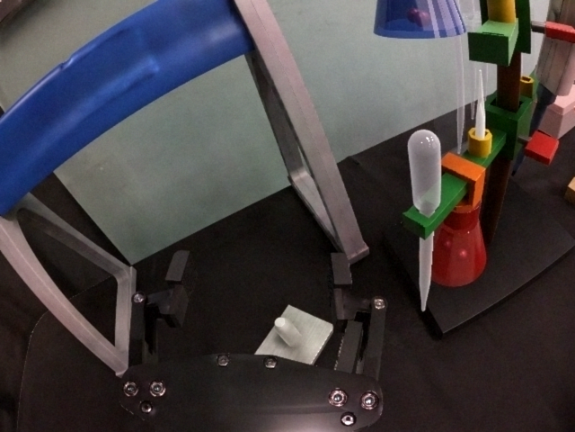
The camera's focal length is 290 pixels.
the surface at (45, 351) z-depth ... 32.2 cm
the surface at (48, 151) z-depth ... 16.9 cm
the green block near (510, 15) z-depth ... 8.1 cm
the surface at (106, 192) z-depth ... 60.0 cm
the surface at (101, 418) z-depth ... 22.7 cm
the surface at (317, 54) z-depth ... 58.2 cm
the surface at (30, 65) to the surface at (378, 273) depth separation ... 10.4 cm
Euclidean distance the green block near (510, 15) to the surface at (317, 54) ... 57.0 cm
